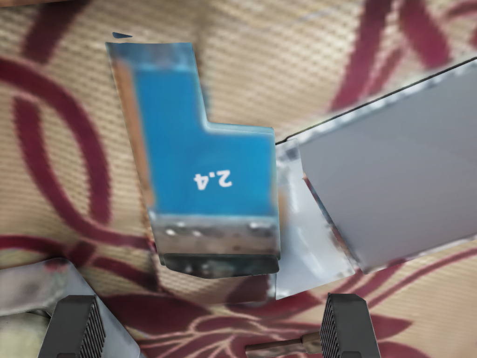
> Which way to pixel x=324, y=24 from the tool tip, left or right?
With respect to the fingers, pixel x=324, y=24 is located on the right.
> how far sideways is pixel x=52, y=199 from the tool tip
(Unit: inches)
The side offset from the fingertips to pixel x=52, y=199 works out to 2.0 in left.
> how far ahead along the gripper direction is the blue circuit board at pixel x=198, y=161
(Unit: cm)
Depth-wise, along the approach, the blue circuit board at pixel x=198, y=161 lies in front of the fingers by 3.9 cm.
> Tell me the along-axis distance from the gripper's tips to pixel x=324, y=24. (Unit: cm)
Ignoring sideways offset, pixel x=324, y=24 is ahead of the fingertips along the gripper's pointing direction by 3.9 cm.
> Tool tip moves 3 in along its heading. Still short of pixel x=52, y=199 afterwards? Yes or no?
No
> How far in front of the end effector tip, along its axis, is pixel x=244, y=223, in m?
Depth-wise, along the approach, pixel x=244, y=223 lies in front of the fingers by 0.040 m.
